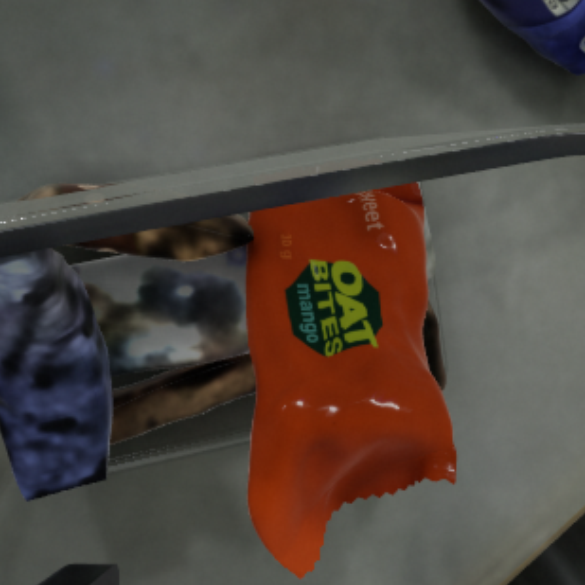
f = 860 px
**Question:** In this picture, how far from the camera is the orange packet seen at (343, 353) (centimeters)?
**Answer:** It's roughly 20.7 centimeters from the lens.

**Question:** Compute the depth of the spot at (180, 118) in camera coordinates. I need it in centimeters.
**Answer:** Approximately 26.3 centimeters.

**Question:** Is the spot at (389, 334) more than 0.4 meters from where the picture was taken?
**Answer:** no

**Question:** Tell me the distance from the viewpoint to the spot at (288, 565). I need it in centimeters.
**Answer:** Close to 19.9 centimeters.

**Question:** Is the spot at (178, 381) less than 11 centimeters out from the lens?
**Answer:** no

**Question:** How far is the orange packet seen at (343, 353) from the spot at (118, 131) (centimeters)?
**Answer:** It comes to 10.5 centimeters.

